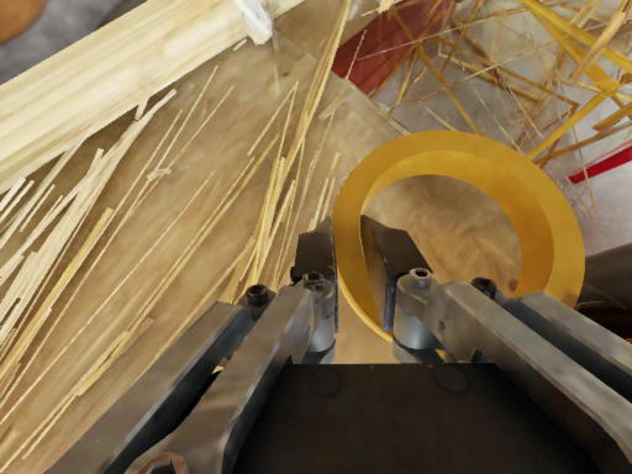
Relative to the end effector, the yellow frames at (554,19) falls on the right.
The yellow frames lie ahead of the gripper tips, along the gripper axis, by 20.5 centimetres.
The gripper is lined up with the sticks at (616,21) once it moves 20.5 centimetres to the right and 10.1 centimetres up.
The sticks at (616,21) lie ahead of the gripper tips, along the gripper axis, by 13.8 centimetres.
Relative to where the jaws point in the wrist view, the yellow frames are 11.5 centimetres up.
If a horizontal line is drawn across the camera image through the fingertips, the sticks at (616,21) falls above it.
